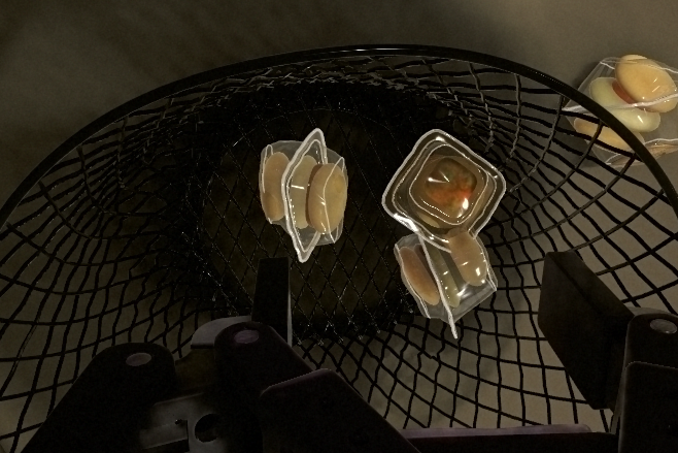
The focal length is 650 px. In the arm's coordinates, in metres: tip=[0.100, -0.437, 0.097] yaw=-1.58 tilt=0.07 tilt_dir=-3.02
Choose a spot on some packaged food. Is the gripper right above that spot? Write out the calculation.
Packaged food: pixel (447, 205)
Going straight down, the gripper lands at: (371, 157)
Offset right in the picture: about 0.024 m
Offset up in the picture: about -0.007 m
Picture right, in the arm's axes = (cos(yaw), sin(yaw)) = (cos(-1.58), sin(-1.58)) = (-0.009, -1.000)
Picture up, in the arm's axes = (-sin(yaw), cos(yaw)) = (1.000, -0.009)
Move = offset right * picture right + offset up * picture up = 0.024 * (-0.009, -1.000) + (-0.007) * (1.000, -0.009) = (-0.007, -0.024) m
Target = tip + move = (0.100, -0.437) + (-0.007, -0.024) = (0.093, -0.461) m
Length of the move = sqrt((-0.007)^2 + (-0.024)^2) = 0.025 m
Lined up (within 0.02 m)? 0.025 >= 0.02, so no
